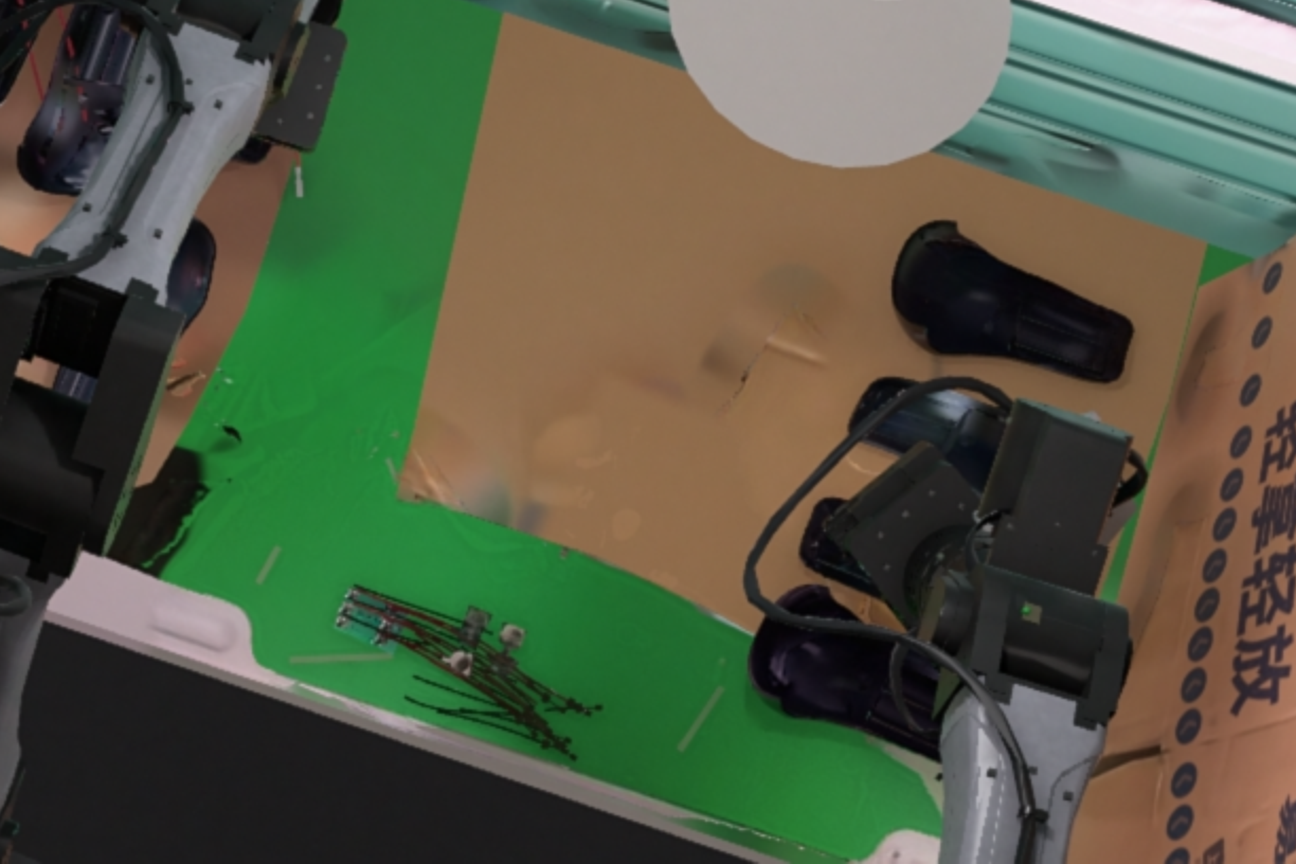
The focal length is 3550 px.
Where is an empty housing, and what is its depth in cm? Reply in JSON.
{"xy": [1000, 308], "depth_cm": 199.0}
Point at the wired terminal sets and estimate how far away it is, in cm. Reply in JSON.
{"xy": [373, 627], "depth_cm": 191.8}
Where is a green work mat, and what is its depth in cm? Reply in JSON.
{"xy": [339, 303], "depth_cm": 198.1}
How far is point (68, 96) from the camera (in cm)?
199.3
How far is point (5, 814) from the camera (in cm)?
174.0
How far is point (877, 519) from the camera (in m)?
1.714
